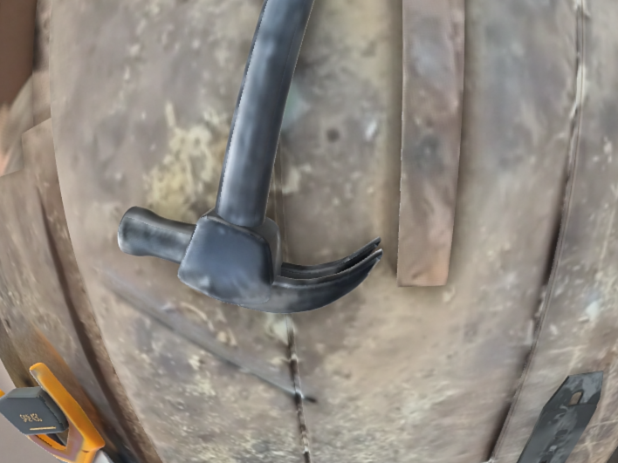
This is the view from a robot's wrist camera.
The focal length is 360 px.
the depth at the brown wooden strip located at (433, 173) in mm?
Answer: Maybe 136 mm.
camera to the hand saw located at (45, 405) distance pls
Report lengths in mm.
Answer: Looks like 228 mm.
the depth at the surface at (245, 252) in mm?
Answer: I'd say 143 mm.
